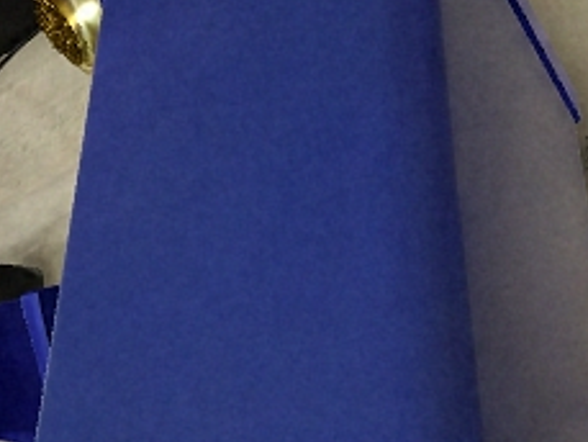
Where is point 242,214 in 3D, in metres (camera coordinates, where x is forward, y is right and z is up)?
(0.137, -0.009, 0.001)

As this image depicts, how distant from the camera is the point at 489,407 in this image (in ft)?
0.371

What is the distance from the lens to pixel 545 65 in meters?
0.225

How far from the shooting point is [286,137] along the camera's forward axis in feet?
0.454

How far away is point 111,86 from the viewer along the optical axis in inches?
6.98

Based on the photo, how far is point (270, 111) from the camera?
0.470 feet

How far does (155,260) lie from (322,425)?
0.170ft

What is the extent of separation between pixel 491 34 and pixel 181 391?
4.29 inches

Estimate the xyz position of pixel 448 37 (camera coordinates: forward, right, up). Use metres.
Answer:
(0.143, 0.030, 0.035)

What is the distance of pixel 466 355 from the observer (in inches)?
4.40

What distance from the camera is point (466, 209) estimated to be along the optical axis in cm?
12.7

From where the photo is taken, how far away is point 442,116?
0.131 meters

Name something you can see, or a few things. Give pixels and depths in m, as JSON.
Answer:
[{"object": "blue hot air station", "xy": [335, 212], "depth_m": 0.125}]
